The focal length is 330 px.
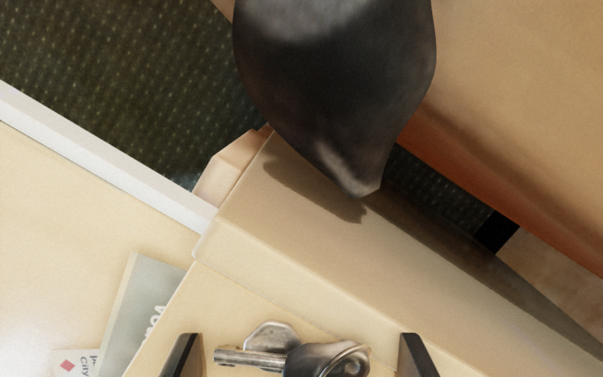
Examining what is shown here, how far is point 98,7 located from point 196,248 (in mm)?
883

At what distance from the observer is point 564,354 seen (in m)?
0.267

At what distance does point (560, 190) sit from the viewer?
166 mm

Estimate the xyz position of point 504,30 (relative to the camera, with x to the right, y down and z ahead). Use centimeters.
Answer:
(8.3, -6.4, 13.7)

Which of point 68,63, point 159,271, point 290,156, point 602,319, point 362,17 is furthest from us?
point 68,63

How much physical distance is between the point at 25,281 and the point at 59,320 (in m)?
0.026

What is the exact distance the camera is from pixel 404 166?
86.6 cm

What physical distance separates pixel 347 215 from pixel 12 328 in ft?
0.661

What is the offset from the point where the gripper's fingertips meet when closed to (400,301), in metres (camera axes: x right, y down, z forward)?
(0.045, -0.010, 0.011)

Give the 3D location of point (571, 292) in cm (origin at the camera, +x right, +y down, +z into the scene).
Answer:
(49.6, 19.1, 61.4)

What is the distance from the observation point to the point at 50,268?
0.165 m

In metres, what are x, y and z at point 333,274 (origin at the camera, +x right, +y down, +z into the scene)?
(0.013, 0.034, 0.133)

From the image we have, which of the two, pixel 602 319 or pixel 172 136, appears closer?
pixel 602 319

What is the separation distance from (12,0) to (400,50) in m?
1.008

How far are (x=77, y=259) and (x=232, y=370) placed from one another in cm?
9.5

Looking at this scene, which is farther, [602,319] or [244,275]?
[602,319]

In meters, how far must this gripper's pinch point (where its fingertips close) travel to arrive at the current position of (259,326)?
0.021

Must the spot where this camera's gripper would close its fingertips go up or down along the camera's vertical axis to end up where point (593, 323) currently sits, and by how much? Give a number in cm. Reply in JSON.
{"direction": "down", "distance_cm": 16.4}

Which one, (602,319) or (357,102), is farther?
(602,319)

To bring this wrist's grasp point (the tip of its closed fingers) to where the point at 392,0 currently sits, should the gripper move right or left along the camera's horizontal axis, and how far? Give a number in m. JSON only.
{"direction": "right", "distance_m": 0.032}

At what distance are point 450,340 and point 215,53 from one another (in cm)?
79.5

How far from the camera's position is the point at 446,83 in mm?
149

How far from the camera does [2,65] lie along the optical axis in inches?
31.24

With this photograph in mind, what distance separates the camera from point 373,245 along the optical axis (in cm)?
20.8

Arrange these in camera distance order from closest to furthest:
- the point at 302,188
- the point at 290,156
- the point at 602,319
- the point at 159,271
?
the point at 159,271 < the point at 302,188 < the point at 290,156 < the point at 602,319

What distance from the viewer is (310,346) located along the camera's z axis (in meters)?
0.125

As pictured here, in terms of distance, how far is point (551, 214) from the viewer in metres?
0.184
